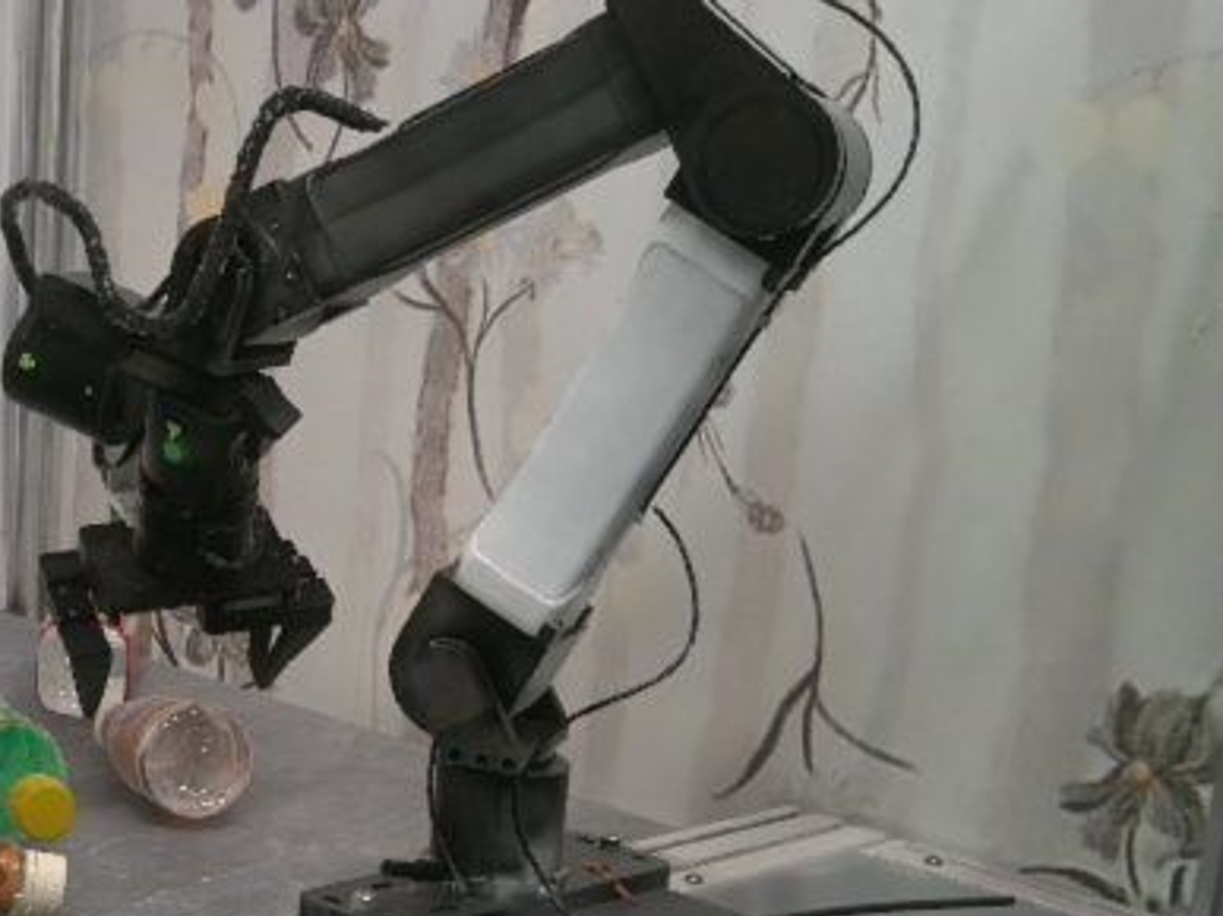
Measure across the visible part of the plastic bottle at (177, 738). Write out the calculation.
Real size ≈ 5.9 cm
Endpoints: (161, 806), (188, 698)
Size in pixels = √((188 − 161)² + (806 − 698)²) = 111 px
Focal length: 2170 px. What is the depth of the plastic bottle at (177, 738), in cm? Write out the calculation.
Depth = focal length × real size ÷ size in pixels = 2170 × 5.9 ÷ 111 = 115.3 cm
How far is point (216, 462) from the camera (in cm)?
103.2
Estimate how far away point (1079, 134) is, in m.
1.130
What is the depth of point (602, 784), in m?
1.404
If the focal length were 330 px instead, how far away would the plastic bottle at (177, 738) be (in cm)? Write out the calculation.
Depth = focal length × real size ÷ size in pixels = 330 × 5.9 ÷ 111 = 17.5 cm
